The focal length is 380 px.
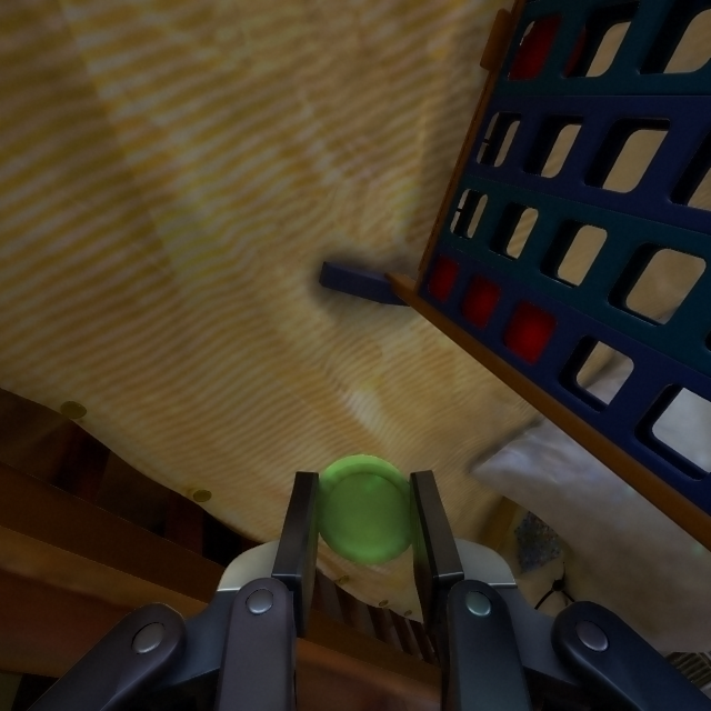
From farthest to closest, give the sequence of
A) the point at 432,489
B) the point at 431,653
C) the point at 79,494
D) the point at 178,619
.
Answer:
the point at 431,653 > the point at 79,494 > the point at 432,489 > the point at 178,619

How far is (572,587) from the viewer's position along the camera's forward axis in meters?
0.691

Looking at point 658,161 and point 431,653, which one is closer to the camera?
point 658,161

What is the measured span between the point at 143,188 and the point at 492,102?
6.72 inches

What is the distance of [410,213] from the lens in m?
0.250

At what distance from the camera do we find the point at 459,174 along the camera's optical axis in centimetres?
19.6

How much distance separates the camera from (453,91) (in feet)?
0.704

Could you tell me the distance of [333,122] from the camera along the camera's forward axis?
0.204 m

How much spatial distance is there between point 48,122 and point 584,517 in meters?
0.512

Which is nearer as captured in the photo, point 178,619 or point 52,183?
point 178,619

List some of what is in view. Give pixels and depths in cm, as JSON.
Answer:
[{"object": "green disc", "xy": [353, 518], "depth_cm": 11.6}, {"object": "blue gameboard", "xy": [660, 103], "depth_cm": 12.0}]

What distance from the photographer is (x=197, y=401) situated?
0.243 m

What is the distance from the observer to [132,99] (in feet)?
0.526

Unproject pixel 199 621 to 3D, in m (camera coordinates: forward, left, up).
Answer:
(0.075, 0.031, -0.054)

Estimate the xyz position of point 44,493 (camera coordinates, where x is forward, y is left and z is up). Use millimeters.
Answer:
(216, 179, -80)

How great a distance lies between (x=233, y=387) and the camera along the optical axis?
248 mm

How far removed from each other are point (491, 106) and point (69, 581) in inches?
12.06

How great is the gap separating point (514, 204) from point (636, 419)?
0.367 feet
